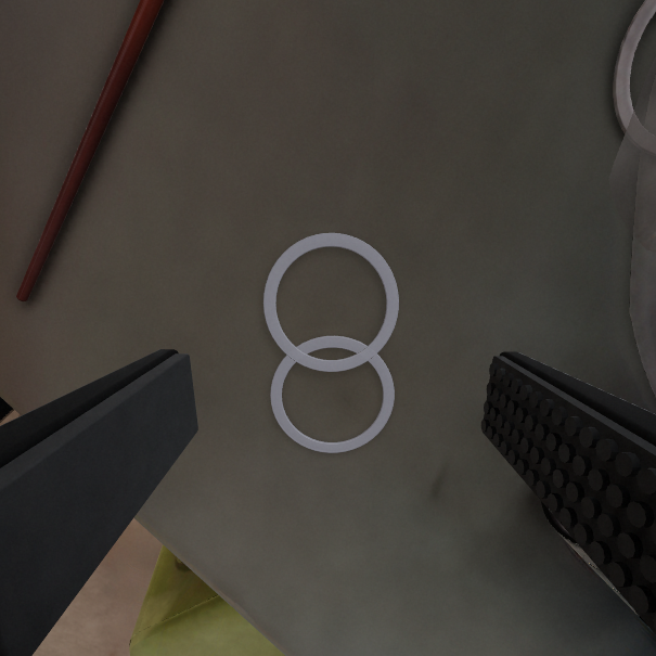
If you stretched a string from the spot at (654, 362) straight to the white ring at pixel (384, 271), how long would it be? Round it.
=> 14 cm
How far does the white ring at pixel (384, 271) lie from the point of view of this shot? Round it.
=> 17 cm
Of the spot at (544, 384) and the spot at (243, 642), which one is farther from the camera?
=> The spot at (243, 642)
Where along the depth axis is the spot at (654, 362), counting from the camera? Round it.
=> 18 cm
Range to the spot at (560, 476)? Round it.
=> 6 cm
